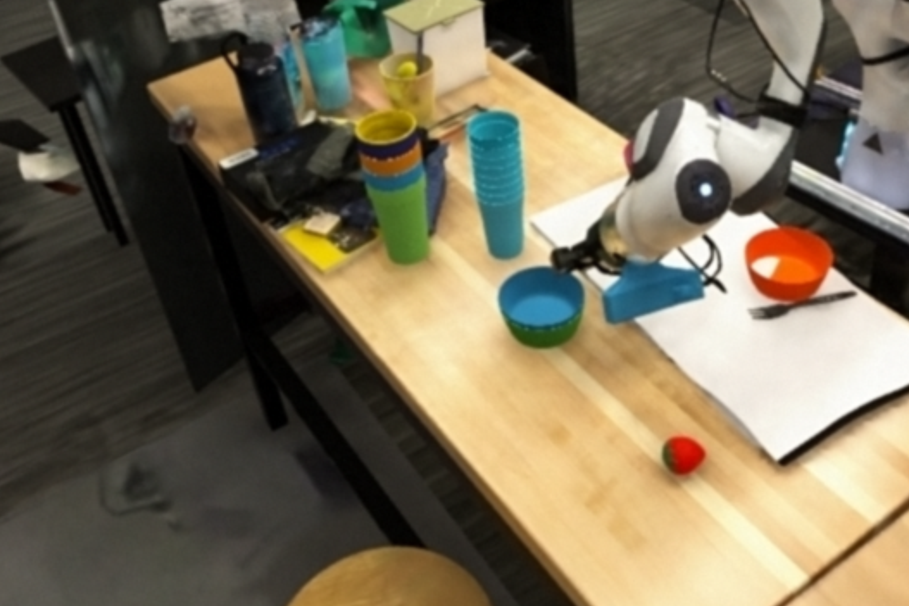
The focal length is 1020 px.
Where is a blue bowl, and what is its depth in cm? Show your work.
Pixel: (549, 301)
Endpoints: (497, 297), (584, 297)
Size in the image = 584 − 497 = 87 px
Actual size ≈ 12.0 cm
Distance from the camera = focal length × actual size ÷ size in the image = 1020 × 12.0 ÷ 87 = 140.7 cm
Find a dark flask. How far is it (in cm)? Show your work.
Pixel: (254, 61)
Endpoints: (239, 90), (285, 73)
Size in the image = √((285 − 239)² + (90 − 73)²) = 49 px
Actual size ≈ 8.5 cm
Distance from the camera = focal length × actual size ÷ size in the image = 1020 × 8.5 ÷ 49 = 176.9 cm
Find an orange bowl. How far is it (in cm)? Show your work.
Pixel: (792, 275)
Endpoints: (746, 265), (831, 265)
Size in the image = 831 − 746 = 85 px
Actual size ≈ 11.6 cm
Distance from the camera = focal length × actual size ÷ size in the image = 1020 × 11.6 ÷ 85 = 139.2 cm
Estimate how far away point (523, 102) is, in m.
1.898
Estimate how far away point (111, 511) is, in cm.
248.5
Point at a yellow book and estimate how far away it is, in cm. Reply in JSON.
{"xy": [311, 249], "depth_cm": 158.2}
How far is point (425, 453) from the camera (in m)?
2.544
